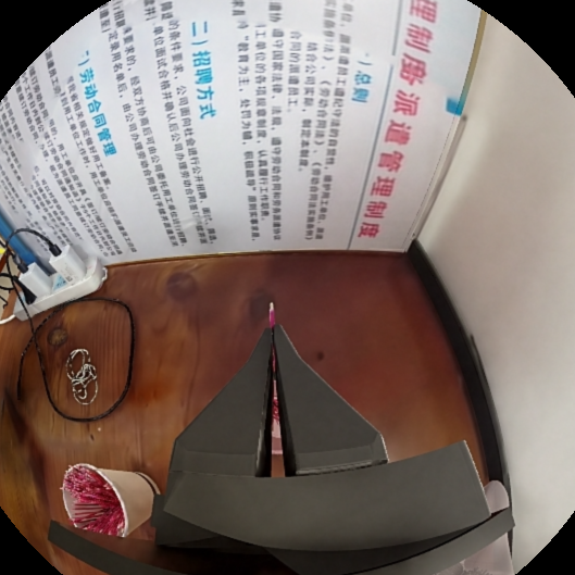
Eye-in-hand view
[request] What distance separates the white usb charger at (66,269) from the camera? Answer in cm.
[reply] 24.4 cm
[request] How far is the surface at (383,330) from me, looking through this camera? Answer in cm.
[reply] 27.5 cm
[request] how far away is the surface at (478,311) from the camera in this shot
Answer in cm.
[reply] 22.6 cm
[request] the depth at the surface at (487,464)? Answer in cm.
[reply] 16.6 cm
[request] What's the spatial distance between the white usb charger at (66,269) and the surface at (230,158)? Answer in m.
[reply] 0.275 m
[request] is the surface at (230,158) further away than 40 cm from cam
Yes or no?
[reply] no
